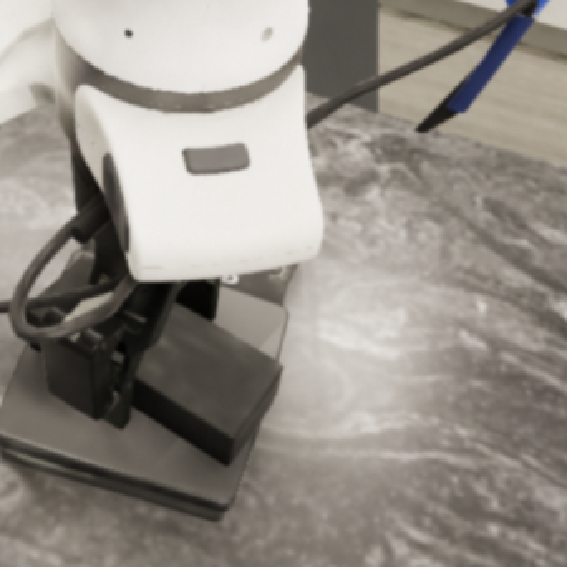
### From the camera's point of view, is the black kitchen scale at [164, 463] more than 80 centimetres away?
nope

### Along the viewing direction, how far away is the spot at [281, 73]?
35.5 centimetres

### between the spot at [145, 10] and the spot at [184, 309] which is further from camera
the spot at [184, 309]

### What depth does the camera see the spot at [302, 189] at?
34.8 centimetres

